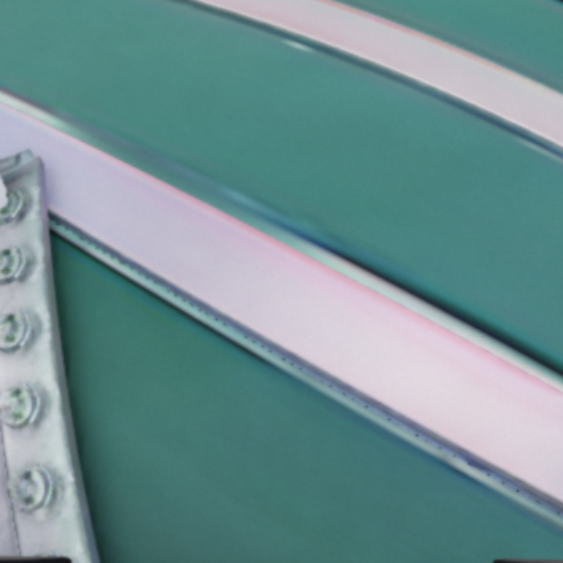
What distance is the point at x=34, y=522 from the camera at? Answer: 0.191 metres or so.
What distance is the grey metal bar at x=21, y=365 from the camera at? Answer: 0.220 metres or so.
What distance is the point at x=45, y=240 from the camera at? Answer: 0.250 metres or so.
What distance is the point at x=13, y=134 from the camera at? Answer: 0.295 metres or so.
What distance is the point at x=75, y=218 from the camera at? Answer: 0.264 metres or so.
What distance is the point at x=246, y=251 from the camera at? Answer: 0.252 metres or so.
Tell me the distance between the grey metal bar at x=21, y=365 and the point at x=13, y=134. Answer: Somewhere around 0.139 metres.
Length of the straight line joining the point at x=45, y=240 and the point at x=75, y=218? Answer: It comes to 0.020 metres.
